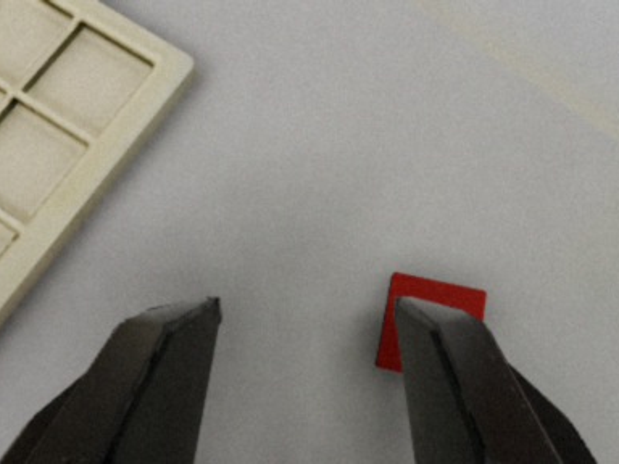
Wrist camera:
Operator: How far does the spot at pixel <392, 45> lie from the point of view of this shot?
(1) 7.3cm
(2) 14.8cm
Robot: 2
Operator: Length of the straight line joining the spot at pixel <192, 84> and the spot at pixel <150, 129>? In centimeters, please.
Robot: 1.9cm
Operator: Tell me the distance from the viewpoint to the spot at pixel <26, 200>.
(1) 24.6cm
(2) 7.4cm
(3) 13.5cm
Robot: 3
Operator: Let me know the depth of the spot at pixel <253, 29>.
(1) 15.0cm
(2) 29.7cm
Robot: 1
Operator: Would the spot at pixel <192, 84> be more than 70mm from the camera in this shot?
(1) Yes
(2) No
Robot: 1
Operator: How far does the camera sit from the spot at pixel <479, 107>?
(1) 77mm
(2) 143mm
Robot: 2
